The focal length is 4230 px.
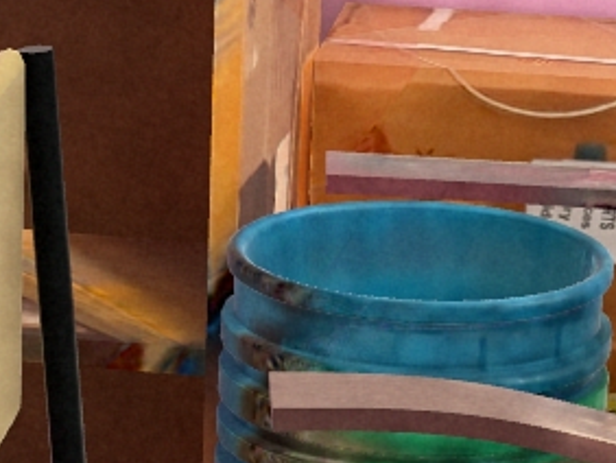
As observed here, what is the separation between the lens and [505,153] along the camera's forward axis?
3.402 metres

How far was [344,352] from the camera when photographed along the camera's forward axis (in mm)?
2944

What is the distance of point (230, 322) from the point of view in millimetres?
3031

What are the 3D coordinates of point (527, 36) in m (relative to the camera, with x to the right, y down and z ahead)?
(0.184, -0.163, 3.538)

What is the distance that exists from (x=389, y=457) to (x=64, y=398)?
43.7 cm

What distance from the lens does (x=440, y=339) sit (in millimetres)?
2931

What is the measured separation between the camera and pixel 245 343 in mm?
2994

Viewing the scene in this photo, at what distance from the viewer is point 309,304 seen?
2.941 m

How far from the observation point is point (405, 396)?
6.830ft

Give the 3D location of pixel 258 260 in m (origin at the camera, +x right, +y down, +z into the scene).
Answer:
(-0.036, 0.022, 3.101)

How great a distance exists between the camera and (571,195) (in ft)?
8.358

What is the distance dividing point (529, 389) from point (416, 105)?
1.641 ft

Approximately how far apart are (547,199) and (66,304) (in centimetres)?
29.8

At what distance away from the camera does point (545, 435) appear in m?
2.055

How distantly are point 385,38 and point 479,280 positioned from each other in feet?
1.296

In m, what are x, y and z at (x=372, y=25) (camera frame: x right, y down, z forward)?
(0.054, -0.174, 3.568)
